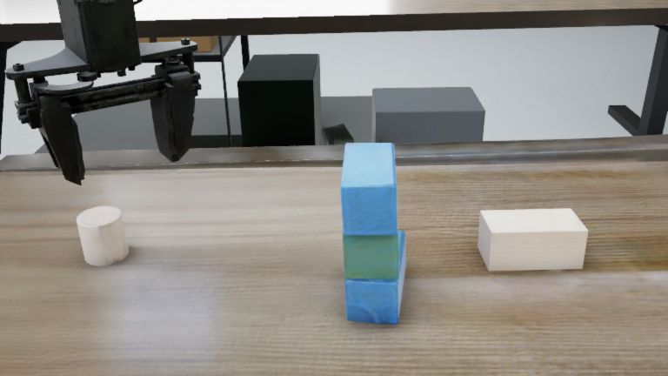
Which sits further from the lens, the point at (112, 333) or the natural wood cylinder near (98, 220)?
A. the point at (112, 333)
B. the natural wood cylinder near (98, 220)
B.
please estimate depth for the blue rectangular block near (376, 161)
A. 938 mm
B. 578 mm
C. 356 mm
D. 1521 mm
C.
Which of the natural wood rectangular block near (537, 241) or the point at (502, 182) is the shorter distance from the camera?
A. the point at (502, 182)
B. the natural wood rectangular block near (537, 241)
B.
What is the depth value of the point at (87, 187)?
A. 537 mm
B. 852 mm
A.
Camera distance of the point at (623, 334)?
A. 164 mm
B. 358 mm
B.
